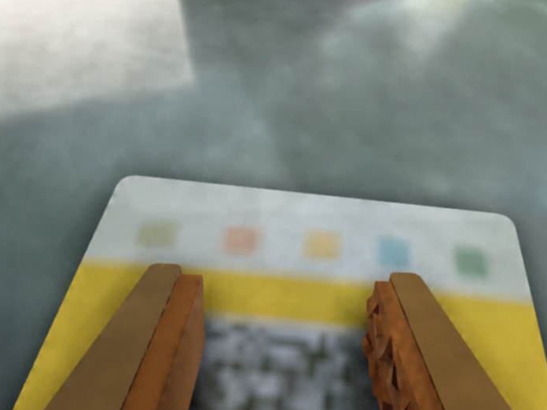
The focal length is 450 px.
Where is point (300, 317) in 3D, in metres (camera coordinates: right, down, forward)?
(0.004, 0.018, 0.073)

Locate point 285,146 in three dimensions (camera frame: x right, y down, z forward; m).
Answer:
(0.003, -0.013, 0.103)

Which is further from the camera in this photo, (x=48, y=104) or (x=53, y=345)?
(x=48, y=104)

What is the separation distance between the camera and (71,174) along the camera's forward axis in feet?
0.316

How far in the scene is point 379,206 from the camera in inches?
3.45

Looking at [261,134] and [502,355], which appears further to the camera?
[261,134]

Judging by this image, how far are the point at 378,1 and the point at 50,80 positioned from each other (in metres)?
0.099

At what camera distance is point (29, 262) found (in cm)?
8.3

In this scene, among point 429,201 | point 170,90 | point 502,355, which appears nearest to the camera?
point 502,355

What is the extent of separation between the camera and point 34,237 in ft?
0.284

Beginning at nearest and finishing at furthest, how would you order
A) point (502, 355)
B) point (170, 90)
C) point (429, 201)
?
point (502, 355) → point (429, 201) → point (170, 90)

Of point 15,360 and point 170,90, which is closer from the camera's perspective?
point 15,360

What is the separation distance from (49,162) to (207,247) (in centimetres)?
4.3

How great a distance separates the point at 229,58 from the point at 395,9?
5.8 cm

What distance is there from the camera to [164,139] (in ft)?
0.339

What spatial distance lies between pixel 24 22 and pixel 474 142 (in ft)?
0.412

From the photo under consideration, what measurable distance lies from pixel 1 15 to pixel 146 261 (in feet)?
0.329

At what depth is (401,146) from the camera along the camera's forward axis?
4.06 inches

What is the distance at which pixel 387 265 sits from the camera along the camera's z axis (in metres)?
0.079

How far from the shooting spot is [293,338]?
71 mm

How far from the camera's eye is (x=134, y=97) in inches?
4.43

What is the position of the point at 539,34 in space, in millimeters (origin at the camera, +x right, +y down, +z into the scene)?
(81, -52, 135)
